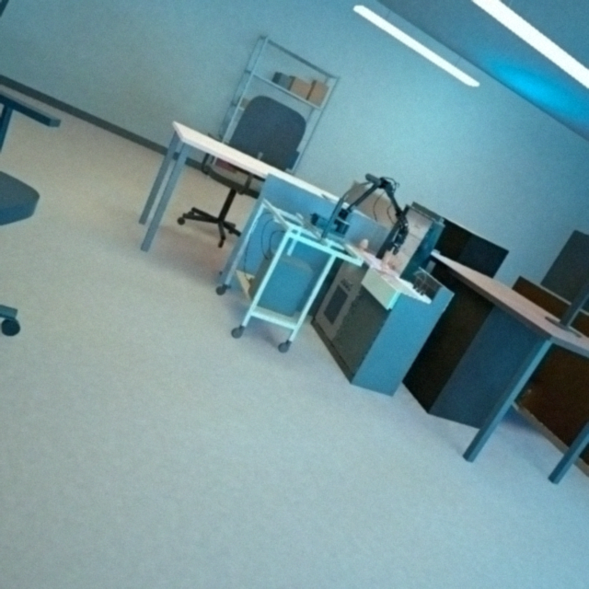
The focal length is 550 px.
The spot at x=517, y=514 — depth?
2.31m

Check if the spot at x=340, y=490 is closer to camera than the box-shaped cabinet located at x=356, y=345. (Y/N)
Y

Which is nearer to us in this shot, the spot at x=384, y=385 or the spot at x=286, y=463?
The spot at x=286, y=463

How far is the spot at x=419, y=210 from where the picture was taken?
3.14m

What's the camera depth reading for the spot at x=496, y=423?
2.52m

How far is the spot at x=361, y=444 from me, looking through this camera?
2.24m

